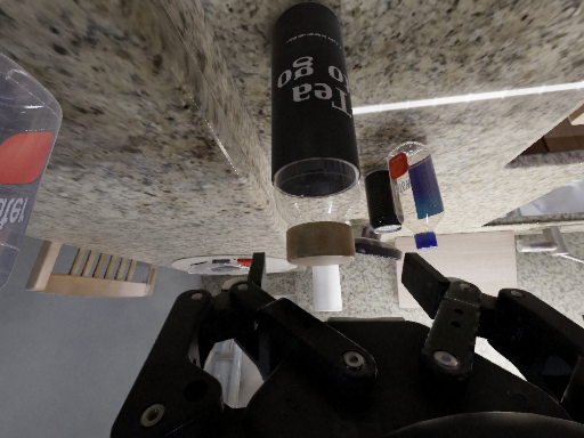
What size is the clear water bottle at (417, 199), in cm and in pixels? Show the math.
Physical size ≈ 15.3 cm
Edges: (403, 143), (425, 231)
Size in pixels = √((425 - 403)² + (231 - 143)²) = 91 px
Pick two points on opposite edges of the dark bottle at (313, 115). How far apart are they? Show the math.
Physical size ≈ 6.5 cm
Edges: (271, 115), (352, 115)
Size in pixels = 352 - 271 = 81 px
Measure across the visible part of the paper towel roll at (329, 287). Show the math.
Physical size ≈ 10.0 cm
Edges: (313, 289), (339, 287)
Size in pixels = √((339 - 313)² + (289 - 287)²) = 26 px
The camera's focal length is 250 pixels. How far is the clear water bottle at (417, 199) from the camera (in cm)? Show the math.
Distance = focal length × physical size / size in pixels = 250 × 15.3 / 91 = 42.0 cm
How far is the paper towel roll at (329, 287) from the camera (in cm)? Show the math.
Distance = focal length × physical size / size in pixels = 250 × 10.0 / 26 = 96.2 cm
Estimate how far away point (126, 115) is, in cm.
19.4
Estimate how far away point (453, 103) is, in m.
0.347
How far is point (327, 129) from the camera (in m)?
0.177
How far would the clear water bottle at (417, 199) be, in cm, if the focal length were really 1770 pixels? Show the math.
Distance = focal length × physical size / size in pixels = 1770 × 15.3 / 91 = 297.6 cm
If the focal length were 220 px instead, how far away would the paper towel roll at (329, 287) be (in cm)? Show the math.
Distance = focal length × physical size / size in pixels = 220 × 10.0 / 26 = 84.6 cm
